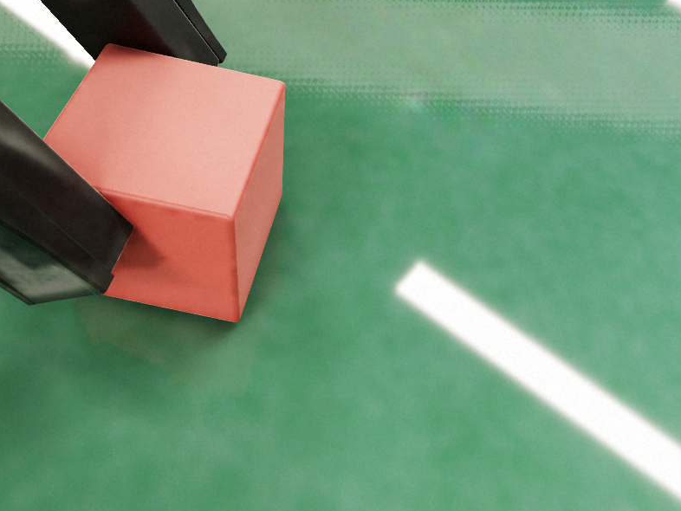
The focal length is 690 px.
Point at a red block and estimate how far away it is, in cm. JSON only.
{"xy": [205, 197], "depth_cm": 11.5}
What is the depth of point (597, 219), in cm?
17.4
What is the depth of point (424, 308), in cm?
15.0
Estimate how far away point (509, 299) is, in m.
0.15
